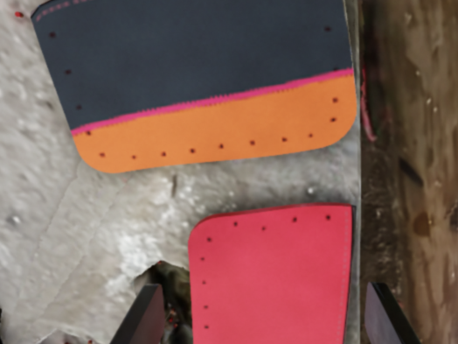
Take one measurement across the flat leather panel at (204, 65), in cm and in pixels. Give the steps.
Real size ≈ 11.1 cm
Endpoints: (54, 85), (351, 47)
Size in pixels = √((351 - 54)² + (85 - 47)²) = 299 px
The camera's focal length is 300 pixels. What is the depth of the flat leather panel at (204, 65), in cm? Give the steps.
Distance from the camera = focal length × real size / size in pixels = 300 × 11.1 / 299 = 11.1 cm
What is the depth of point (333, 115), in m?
0.117
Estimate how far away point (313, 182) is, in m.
0.129
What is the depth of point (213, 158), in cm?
12.2
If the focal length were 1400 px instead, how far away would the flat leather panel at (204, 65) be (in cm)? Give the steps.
Distance from the camera = focal length × real size / size in pixels = 1400 × 11.1 / 299 = 52.0 cm
